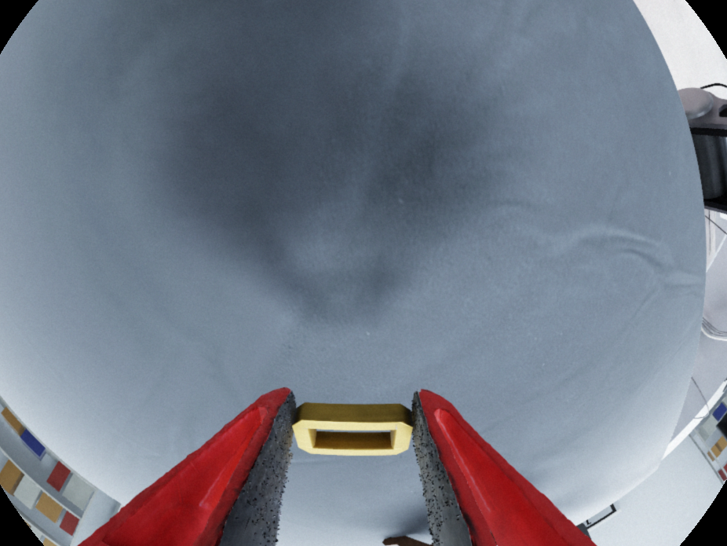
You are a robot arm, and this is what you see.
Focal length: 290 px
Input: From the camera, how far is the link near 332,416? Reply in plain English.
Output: I'd say 6.3 centimetres.
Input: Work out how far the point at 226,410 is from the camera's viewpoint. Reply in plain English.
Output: The point at 226,410 sits about 13.4 centimetres away.
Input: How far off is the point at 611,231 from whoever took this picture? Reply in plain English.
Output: About 9.7 centimetres from the camera.
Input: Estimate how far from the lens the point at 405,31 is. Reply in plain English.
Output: The depth is 6.8 centimetres.
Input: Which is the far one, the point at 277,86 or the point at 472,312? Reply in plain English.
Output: Probably the point at 472,312.
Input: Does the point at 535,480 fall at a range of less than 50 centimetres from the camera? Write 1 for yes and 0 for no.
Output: 1
